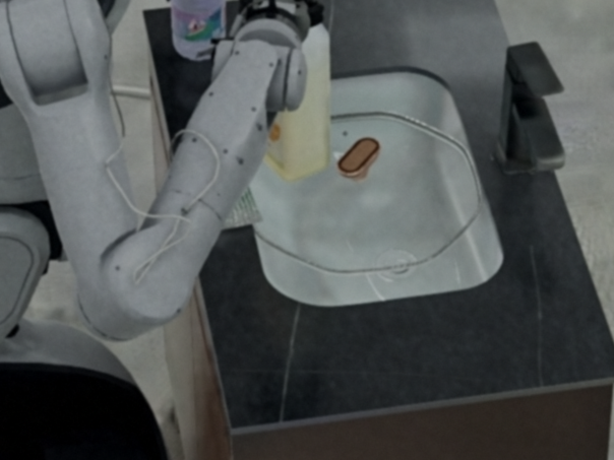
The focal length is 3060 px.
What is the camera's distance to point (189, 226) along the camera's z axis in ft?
10.849

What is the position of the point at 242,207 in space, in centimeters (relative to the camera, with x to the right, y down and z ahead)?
(-8.1, -2.8, 387.4)

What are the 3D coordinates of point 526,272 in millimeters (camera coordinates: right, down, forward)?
(273, 53, 3809)

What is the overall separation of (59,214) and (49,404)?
3.286 ft

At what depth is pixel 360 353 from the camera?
370.6 cm

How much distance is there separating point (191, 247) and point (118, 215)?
0.093 m

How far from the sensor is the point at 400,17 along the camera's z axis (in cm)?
418.9

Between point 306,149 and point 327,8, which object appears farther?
point 327,8

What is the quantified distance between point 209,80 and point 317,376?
1.889 ft

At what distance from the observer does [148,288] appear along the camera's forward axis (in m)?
3.314

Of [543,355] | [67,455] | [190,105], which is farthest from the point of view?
[67,455]

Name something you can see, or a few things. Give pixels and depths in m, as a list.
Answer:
- tap (531, 56): 3.840 m

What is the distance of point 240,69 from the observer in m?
3.457

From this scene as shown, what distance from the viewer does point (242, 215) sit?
12.688ft

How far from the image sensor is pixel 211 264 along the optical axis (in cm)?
382.6

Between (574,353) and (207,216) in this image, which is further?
(574,353)

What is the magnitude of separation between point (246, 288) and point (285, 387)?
0.178 metres

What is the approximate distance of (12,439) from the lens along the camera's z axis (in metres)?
4.338
